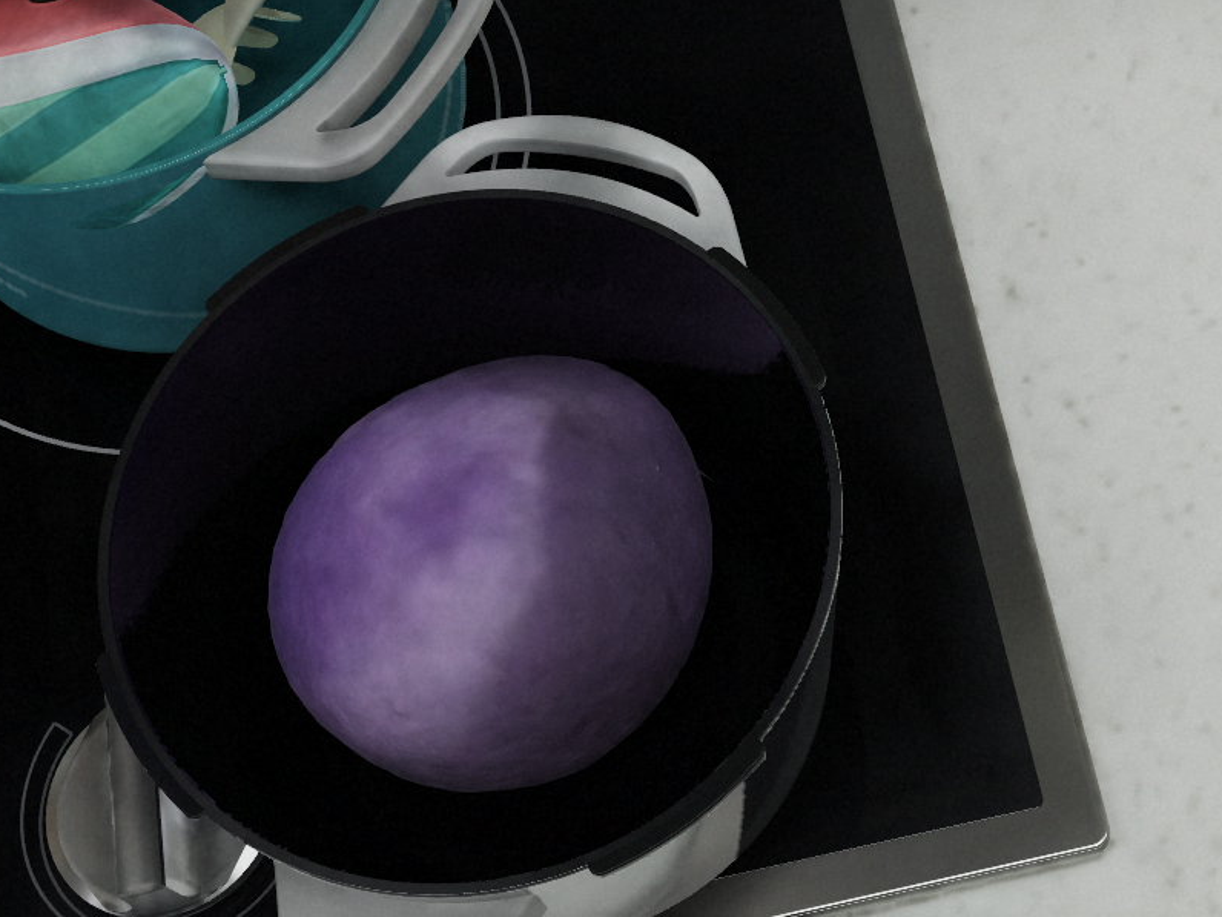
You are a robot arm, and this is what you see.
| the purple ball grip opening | 0.075 m |
